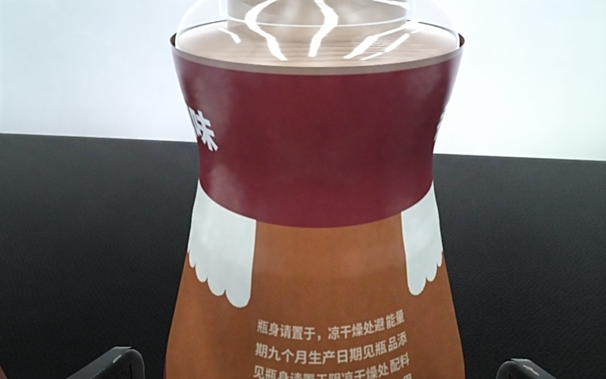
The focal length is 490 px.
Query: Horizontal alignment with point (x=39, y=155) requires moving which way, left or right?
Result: Left, judging by the image.
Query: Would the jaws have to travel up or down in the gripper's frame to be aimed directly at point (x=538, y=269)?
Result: Move down.
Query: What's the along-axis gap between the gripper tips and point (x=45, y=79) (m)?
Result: 0.312 m more.
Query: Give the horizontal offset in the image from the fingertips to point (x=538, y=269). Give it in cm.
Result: For point (x=538, y=269): 11.3 cm to the right.
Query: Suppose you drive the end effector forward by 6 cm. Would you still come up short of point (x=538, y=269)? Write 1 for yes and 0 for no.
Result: 1
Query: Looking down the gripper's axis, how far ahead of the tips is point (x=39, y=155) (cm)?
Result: It's 27.2 cm.
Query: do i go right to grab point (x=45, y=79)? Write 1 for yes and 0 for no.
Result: 0
